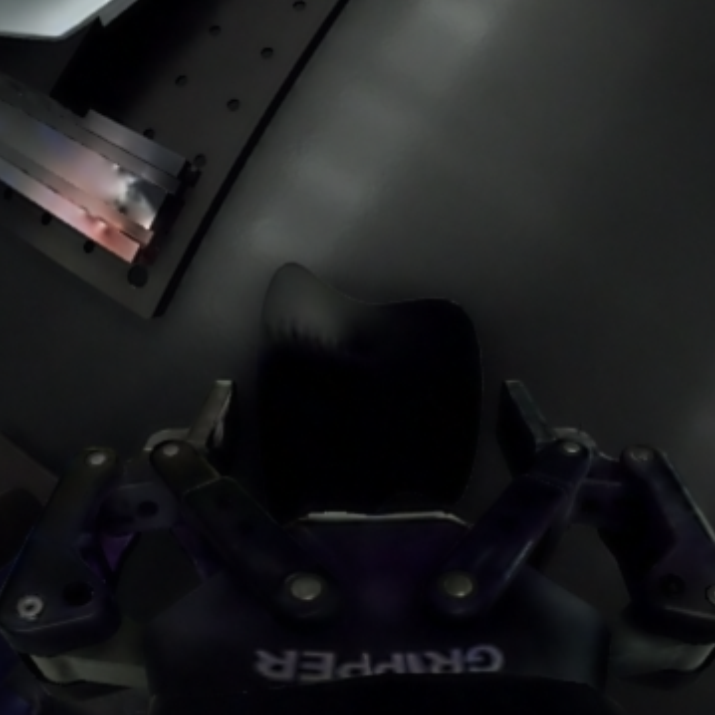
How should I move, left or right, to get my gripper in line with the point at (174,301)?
left
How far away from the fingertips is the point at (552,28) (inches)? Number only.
6.8
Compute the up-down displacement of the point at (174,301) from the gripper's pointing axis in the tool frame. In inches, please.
0.8 up
